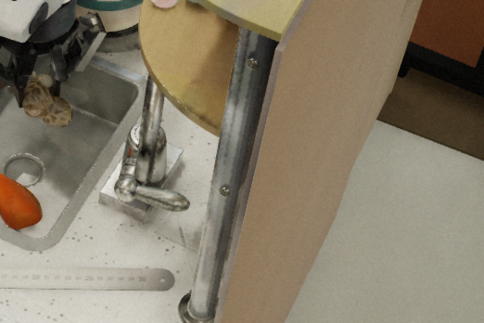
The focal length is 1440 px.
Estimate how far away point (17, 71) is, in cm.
144.7
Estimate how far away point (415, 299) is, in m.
2.057
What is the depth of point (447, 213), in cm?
215.8
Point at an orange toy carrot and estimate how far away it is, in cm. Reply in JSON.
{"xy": [21, 200], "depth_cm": 147.1}
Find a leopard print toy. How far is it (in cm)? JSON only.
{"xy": [51, 114], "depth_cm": 148.5}
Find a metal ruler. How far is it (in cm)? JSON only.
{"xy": [88, 276], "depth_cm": 136.3}
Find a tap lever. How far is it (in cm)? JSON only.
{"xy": [131, 187], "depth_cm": 137.0}
